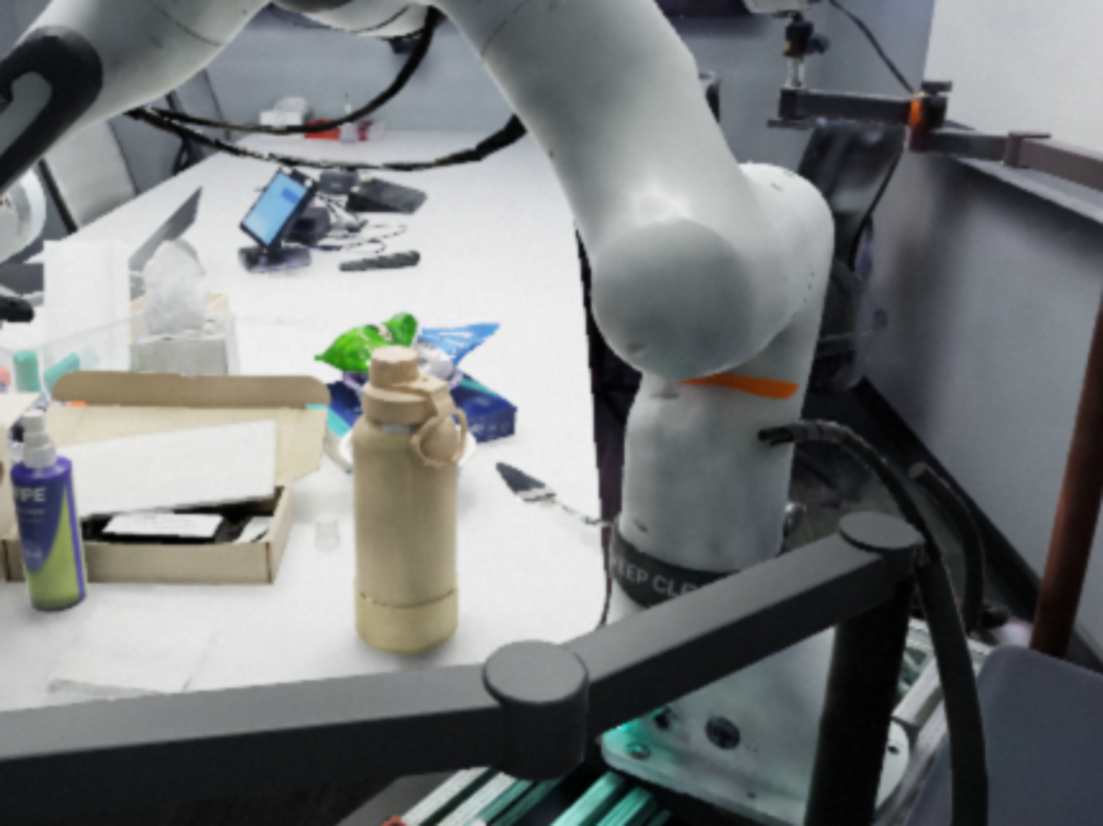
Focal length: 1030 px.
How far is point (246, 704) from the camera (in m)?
0.291
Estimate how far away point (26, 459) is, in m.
0.907
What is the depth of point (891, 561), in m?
0.374
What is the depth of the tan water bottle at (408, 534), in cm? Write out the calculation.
Physical span ≈ 8.8 cm
Endpoints: (353, 534), (457, 534)
Apparent span = 457 - 353 = 104 px
Distance from the camera = focal length × physical span / apparent span = 1030 × 8.8 / 104 = 87.2 cm
